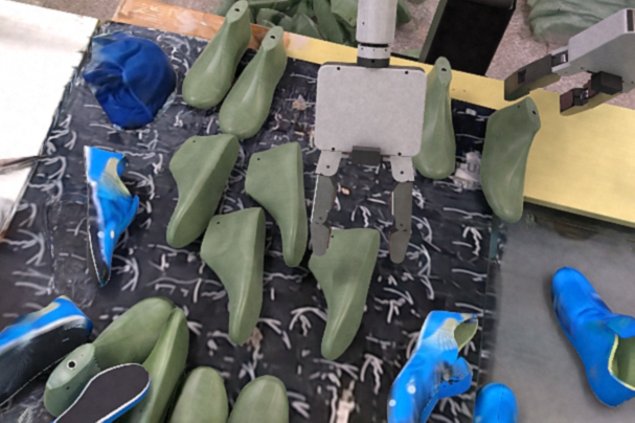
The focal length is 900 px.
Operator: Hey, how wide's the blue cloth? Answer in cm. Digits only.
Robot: 16
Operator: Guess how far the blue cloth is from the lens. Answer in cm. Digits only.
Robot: 166
